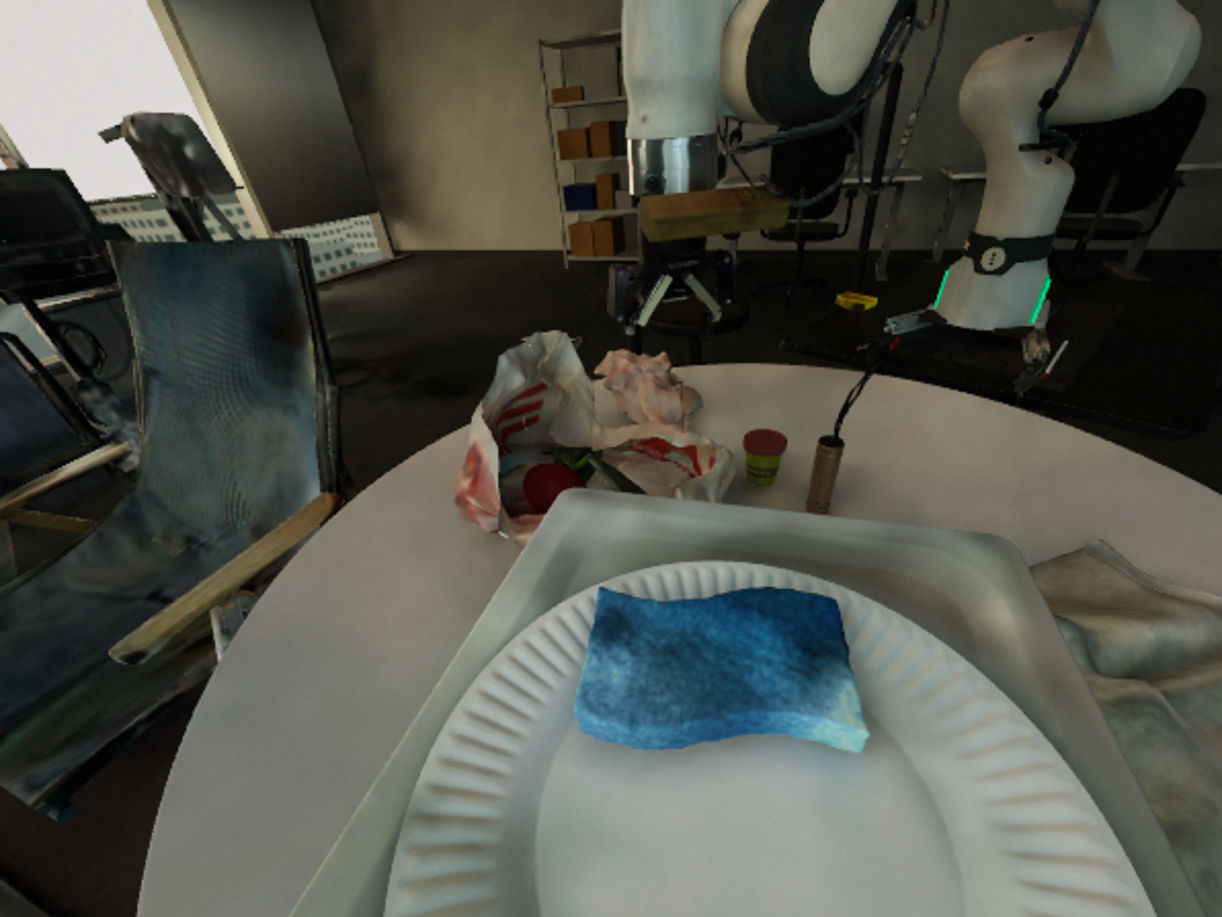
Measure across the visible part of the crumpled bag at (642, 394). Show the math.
Actual size: about 9.7 cm
Edge pixels: (621, 413), (670, 371)
Size in the image = sqrt((670 - 621)^2 + (413 - 371)^2) = 65 px
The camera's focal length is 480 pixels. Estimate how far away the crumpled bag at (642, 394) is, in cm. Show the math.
Depth = focal length * actual size / size in the image = 480 * 9.7 / 65 = 71.6 cm
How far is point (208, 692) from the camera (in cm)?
40.2
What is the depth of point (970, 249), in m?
0.810
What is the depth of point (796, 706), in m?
0.181
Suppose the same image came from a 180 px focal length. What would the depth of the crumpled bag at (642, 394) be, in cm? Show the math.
Depth = focal length * actual size / size in the image = 180 * 9.7 / 65 = 26.9 cm
